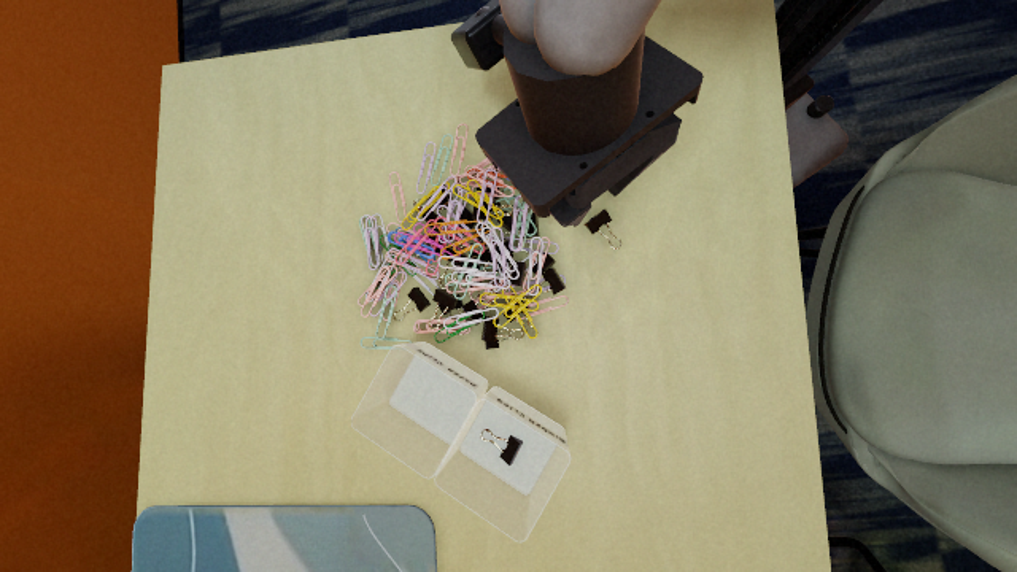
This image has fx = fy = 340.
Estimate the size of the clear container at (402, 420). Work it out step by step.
Real size ≈ 15.4 cm
Edge pixels: (372, 379), (552, 492)
Size in pixels = √((552 - 372)² + (492 - 379)²) = 213 px
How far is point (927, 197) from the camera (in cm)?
50.2
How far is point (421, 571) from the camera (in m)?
0.286
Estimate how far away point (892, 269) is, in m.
0.507
